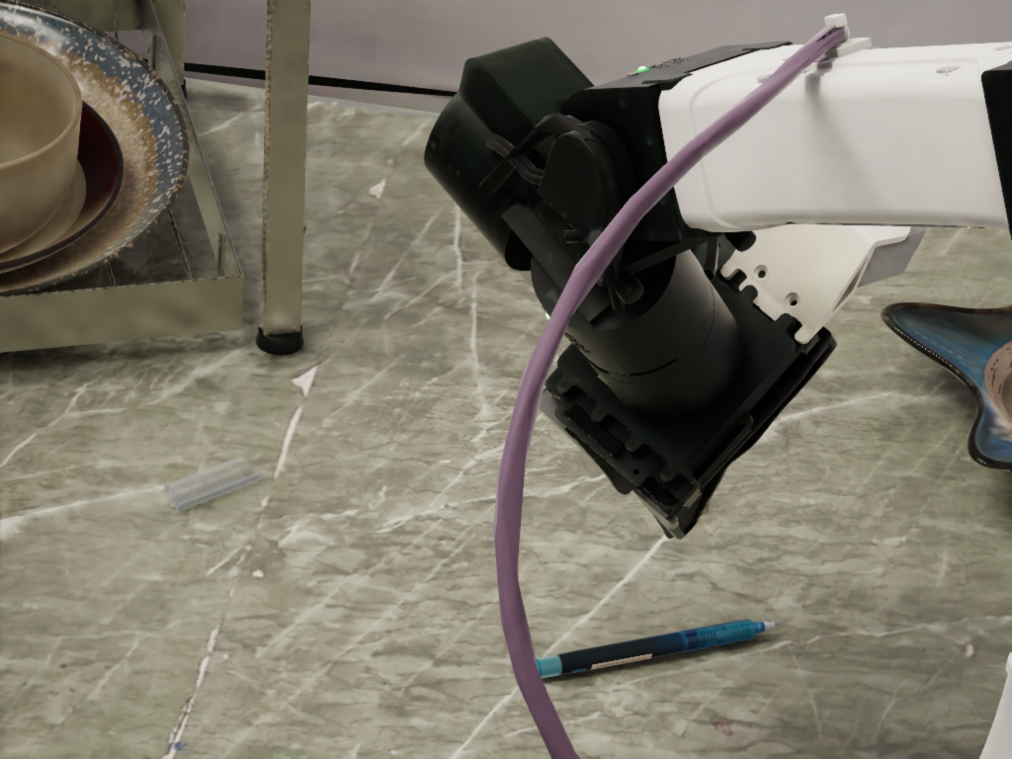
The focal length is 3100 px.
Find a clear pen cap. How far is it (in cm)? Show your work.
Position in the image: (182, 489)
Endpoints: (166, 500), (250, 468)
Apparent size = sqrt((250 - 166)**2 + (500 - 468)**2) = 90 px
Actual size ~ 4.4 cm
Distance = focal length * actual size / apparent size = 3100 * 4.4 / 90 = 151.6 cm
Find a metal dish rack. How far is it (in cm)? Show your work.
Position in the image: (278, 176)
Endpoints: (263, 177), (305, 178)
Apparent size = sqrt((305 - 263)**2 + (178 - 177)**2) = 42 px
Actual size ~ 2.1 cm
Distance = focal length * actual size / apparent size = 3100 * 2.1 / 42 = 155.0 cm
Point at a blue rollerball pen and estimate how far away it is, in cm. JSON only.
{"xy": [694, 641], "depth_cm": 141.0}
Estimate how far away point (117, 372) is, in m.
1.569
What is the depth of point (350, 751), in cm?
134.2
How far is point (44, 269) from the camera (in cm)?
158.9
